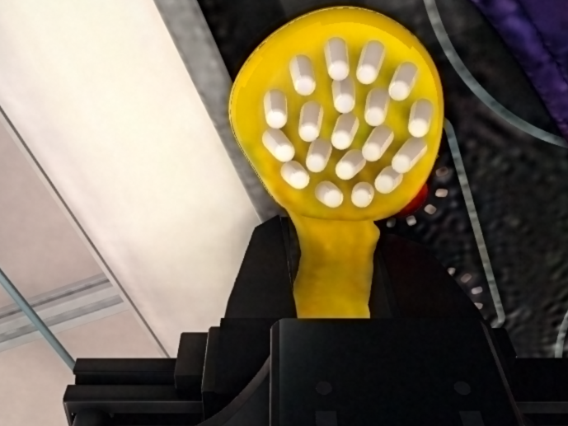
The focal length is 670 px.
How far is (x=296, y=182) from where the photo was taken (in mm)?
120

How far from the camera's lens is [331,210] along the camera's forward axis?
135 millimetres

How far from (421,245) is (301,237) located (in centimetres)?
2.7

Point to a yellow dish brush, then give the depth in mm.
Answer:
[332,89], 124 mm

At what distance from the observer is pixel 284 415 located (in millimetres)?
71

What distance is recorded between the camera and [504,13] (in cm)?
12.6

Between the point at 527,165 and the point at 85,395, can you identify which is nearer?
the point at 85,395

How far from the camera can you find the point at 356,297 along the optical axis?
159 millimetres

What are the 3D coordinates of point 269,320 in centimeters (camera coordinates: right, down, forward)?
(-0.2, 1.9, 11.6)

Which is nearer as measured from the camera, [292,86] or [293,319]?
[293,319]

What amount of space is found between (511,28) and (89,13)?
0.083 m

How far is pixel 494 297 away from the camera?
0.557ft

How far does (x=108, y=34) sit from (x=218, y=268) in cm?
6.3

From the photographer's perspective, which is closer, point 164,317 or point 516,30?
point 516,30

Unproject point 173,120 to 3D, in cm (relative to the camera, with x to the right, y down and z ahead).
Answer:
(-2.4, -2.0, 14.6)

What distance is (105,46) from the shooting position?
0.137m

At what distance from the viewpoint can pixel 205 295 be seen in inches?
6.78

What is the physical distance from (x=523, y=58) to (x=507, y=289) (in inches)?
2.47
